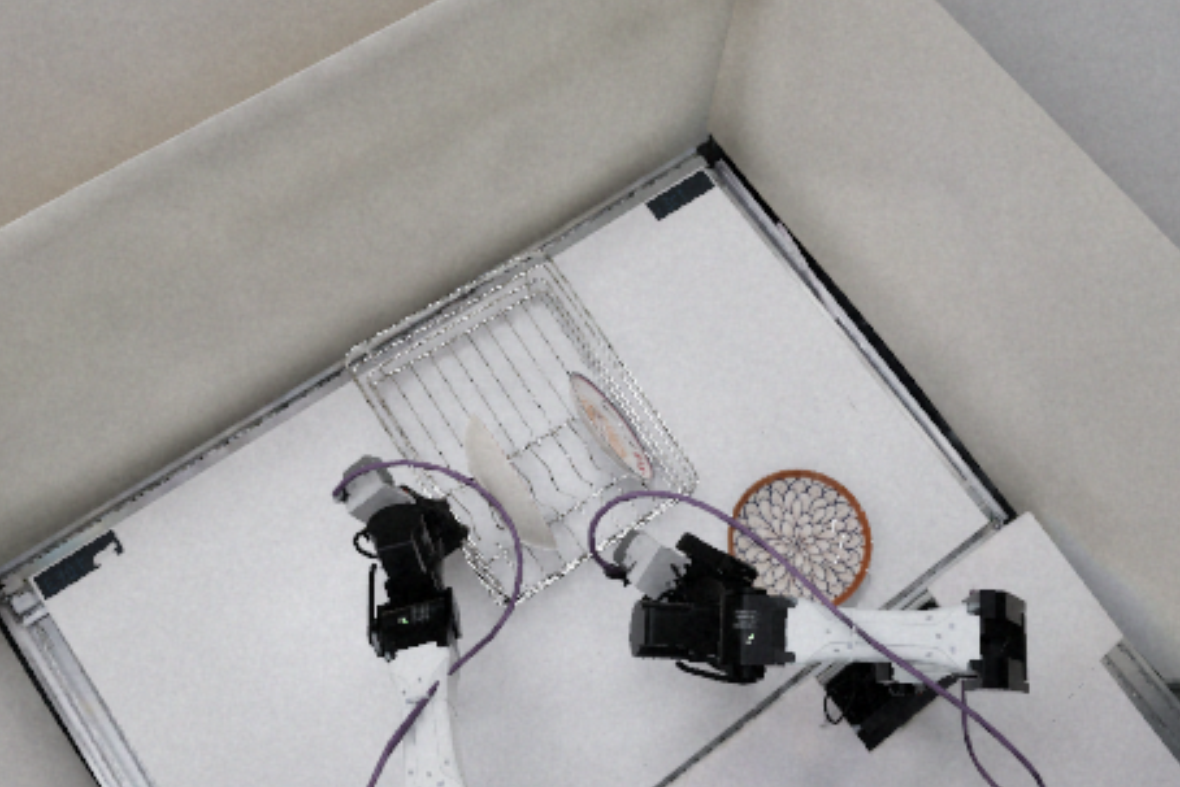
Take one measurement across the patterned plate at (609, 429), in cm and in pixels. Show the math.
Physical span ≈ 17.7 cm
Opposite edges: (569, 376), (649, 482)
Span in the image = sqrt((649 - 569)^2 + (482 - 376)^2) = 133 px
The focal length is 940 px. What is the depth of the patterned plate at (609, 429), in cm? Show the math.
Depth = focal length * physical span / span in the image = 940 * 17.7 / 133 = 125.1 cm
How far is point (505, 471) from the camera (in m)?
1.111
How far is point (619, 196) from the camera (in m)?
1.479
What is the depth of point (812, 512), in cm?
134.9
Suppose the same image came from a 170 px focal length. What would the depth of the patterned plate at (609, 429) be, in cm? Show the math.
Depth = focal length * physical span / span in the image = 170 * 17.7 / 133 = 22.6 cm
